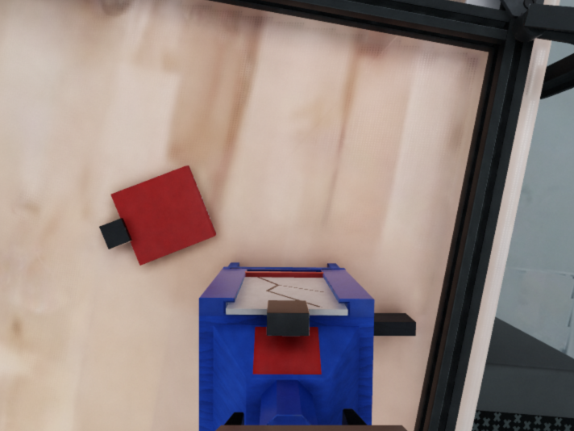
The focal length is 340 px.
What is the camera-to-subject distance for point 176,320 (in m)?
0.260

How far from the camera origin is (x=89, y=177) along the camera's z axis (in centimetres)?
25.3

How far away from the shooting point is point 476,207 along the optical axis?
242mm

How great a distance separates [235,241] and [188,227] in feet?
0.122

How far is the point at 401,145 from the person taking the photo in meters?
0.259

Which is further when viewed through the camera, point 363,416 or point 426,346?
point 426,346

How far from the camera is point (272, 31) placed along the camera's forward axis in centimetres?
25.2

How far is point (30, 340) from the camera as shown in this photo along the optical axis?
25.7 cm

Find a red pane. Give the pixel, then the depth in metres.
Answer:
(155,206), 0.250 metres

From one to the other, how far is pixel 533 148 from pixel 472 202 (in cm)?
111.4

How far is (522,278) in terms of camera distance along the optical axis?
1.132m

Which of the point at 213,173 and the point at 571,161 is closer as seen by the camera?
the point at 213,173

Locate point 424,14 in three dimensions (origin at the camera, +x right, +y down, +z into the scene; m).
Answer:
(0.095, -0.138, 0.235)

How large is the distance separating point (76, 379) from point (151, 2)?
0.958 feet

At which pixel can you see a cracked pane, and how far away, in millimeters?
[297, 297], 176 millimeters

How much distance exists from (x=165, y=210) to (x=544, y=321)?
1344 mm

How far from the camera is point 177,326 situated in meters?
0.260

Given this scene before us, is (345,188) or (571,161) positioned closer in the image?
(345,188)

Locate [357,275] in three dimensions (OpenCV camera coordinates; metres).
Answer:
(0.054, 0.046, 0.262)
